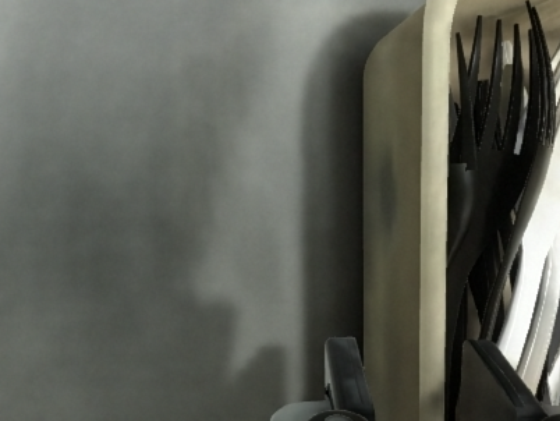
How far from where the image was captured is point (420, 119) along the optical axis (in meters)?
0.161

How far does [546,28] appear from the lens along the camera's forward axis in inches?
8.79

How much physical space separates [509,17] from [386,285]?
8.5 cm

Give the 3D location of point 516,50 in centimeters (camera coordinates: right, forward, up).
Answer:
(6.5, 19.6, 4.4)

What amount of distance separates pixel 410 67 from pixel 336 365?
0.070 meters

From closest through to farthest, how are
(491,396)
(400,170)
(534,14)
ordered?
(491,396) → (400,170) → (534,14)

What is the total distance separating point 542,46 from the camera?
0.636ft

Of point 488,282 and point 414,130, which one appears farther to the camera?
point 488,282

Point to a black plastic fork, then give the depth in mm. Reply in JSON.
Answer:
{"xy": [549, 105], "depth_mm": 192}

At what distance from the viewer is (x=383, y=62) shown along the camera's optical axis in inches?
7.06

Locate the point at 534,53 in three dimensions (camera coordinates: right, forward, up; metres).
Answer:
(0.071, 0.200, 0.044)

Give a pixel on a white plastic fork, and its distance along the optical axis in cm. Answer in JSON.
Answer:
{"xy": [538, 248], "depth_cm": 21.1}

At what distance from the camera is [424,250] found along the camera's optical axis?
0.151 meters

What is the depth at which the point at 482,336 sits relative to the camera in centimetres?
20.0

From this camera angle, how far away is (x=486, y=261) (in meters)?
0.210

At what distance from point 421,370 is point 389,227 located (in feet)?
0.132

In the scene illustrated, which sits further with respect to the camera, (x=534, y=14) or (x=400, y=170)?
(x=534, y=14)

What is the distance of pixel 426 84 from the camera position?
14.4 centimetres
